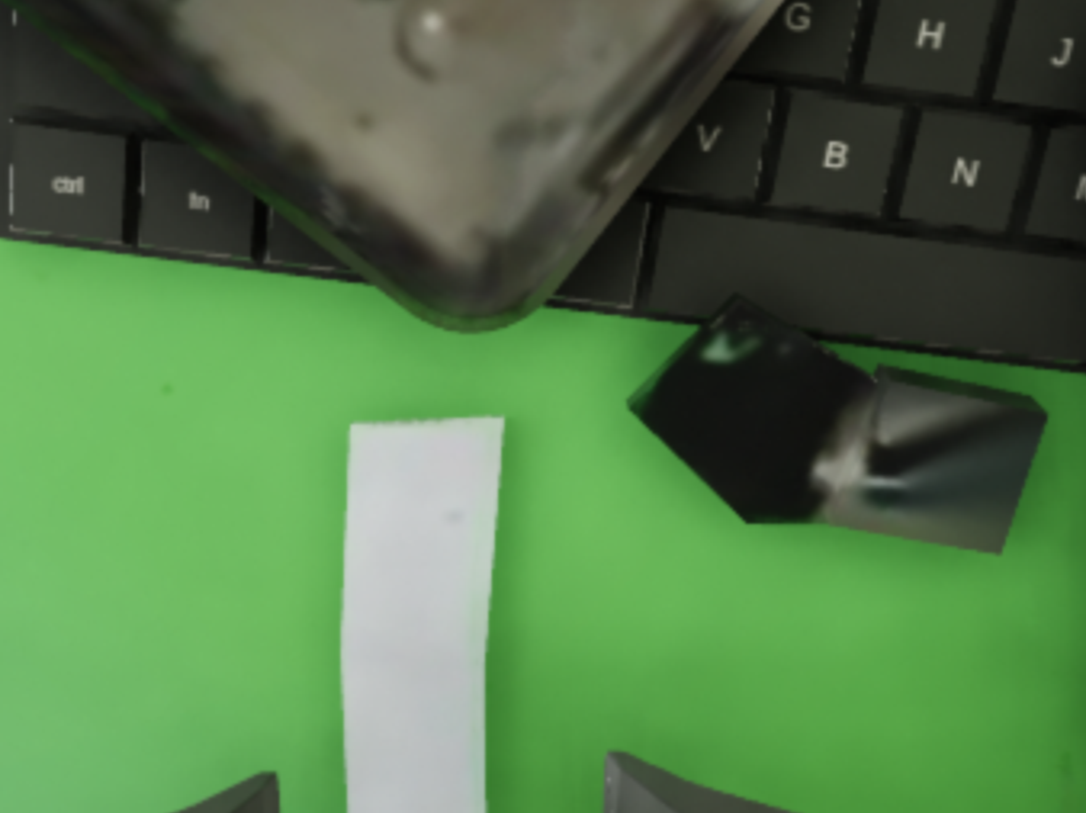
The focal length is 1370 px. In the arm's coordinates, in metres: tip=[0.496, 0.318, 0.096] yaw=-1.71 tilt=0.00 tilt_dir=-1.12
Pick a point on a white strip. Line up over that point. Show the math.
White strip: at (419, 493)
Spot straight below the gripper: (442, 767)
Gap right in the image ≈ -0.003 m
Gap up in the image ≈ 0.046 m
Image right, in the arm's axes = (cos(yaw), sin(yaw)) = (cos(-1.71), sin(-1.71)) = (-0.139, -0.990)
Image up, in the arm's axes = (-sin(yaw), cos(yaw)) = (0.990, -0.139)
Move = gap right * image right + gap up * image up = -0.003 * (-0.139, -0.990) + 0.046 * (0.990, -0.139) = (0.046, -0.003) m
Goal = tip + move = (0.496, 0.318) + (0.046, -0.003) = (0.542, 0.315) m
Length of the move = sqrt(0.046^2 + (-0.003)^2) = 0.046 m
Lined up before the move (within 0.02 m)? 0.046 >= 0.02, so no
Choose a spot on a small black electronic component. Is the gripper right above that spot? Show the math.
Small black electronic component: at (804, 425)
Spot straight below the gripper: (442, 767)
Gap right in the image ≈ 0.051 m
Gap up in the image ≈ 0.058 m
Image right, in the arm's axes = (cos(yaw), sin(yaw)) = (cos(-1.71), sin(-1.71)) = (-0.139, -0.990)
Image up, in the arm's axes = (-sin(yaw), cos(yaw)) = (0.990, -0.139)
Move = gap right * image right + gap up * image up = 0.051 * (-0.139, -0.990) + 0.058 * (0.990, -0.139) = (0.050, -0.059) m
Goal = tip + move = (0.496, 0.318) + (0.050, -0.059) = (0.546, 0.259) m
Length of the move = sqrt(0.050^2 + (-0.059)^2) = 0.077 m
Lined up (within 0.02 m)? 0.077 >= 0.02, so no
